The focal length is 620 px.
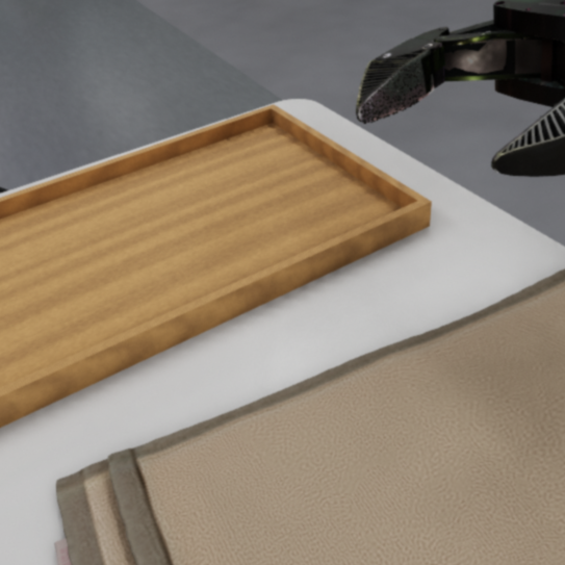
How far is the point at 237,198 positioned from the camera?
58.8 cm

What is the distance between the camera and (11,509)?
1.188ft

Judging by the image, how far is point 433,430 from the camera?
366 millimetres

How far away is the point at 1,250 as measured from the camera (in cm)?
55.7

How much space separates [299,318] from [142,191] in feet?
0.790

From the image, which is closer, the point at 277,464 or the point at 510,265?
the point at 277,464

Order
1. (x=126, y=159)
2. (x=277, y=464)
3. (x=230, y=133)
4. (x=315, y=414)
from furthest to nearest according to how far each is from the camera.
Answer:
(x=230, y=133) > (x=126, y=159) > (x=315, y=414) > (x=277, y=464)

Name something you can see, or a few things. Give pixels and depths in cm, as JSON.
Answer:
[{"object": "wooden tray wall", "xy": [27, 396], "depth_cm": 40.9}]

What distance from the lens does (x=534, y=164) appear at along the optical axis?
0.952 feet

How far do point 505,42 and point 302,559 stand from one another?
0.312 metres

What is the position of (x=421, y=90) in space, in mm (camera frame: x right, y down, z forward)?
(86, -118, 386)

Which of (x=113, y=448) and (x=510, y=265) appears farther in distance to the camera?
(x=510, y=265)

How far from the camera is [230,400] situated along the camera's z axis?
0.410m

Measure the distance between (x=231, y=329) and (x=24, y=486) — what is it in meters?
0.171

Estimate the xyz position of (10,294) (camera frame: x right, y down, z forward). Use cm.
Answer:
(-21.9, 1.0, 50.6)

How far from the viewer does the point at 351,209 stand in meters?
0.556

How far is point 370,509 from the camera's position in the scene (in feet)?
1.091

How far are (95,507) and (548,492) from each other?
0.249 meters
